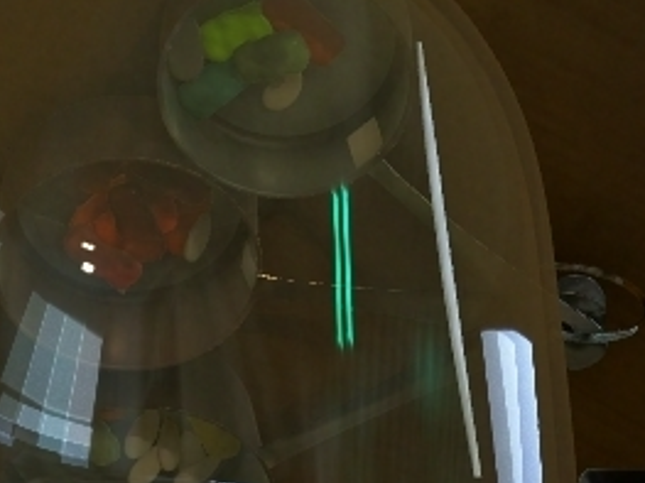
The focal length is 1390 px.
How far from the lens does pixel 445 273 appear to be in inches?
4.35

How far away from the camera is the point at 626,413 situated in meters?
0.449

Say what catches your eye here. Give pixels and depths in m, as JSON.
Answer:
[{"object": "measuring cups", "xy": [580, 319], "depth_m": 0.374}]

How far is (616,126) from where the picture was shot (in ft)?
1.263

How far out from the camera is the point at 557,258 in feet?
1.346

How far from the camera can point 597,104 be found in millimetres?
380

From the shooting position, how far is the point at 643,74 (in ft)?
1.234
